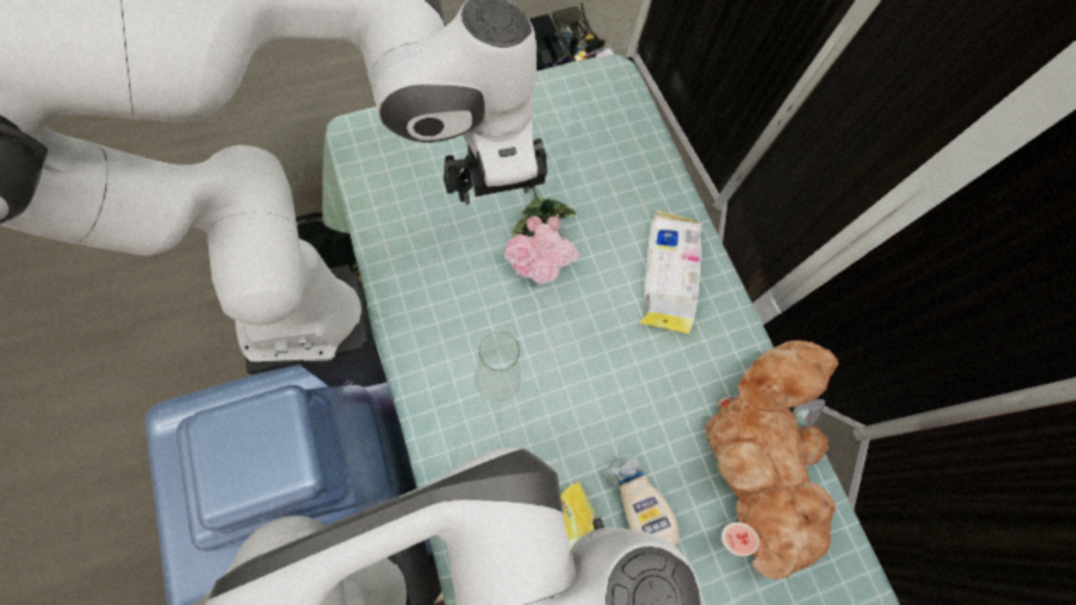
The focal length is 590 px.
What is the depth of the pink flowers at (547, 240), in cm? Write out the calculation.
True span: about 14.0 cm
Edges: (515, 225), (579, 255)
Span in pixels = sqrt((579 - 515)^2 + (255 - 225)^2) = 71 px
Distance = focal length * true span / span in pixels = 590 * 14.0 / 71 = 116.3 cm
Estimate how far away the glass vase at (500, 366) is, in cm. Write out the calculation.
True span: about 7.2 cm
Edges: (476, 366), (519, 366)
Span in pixels = 519 - 476 = 43 px
Distance = focal length * true span / span in pixels = 590 * 7.2 / 43 = 98.8 cm
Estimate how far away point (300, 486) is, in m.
0.985
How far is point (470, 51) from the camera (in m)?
0.573
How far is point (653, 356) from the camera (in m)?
1.133
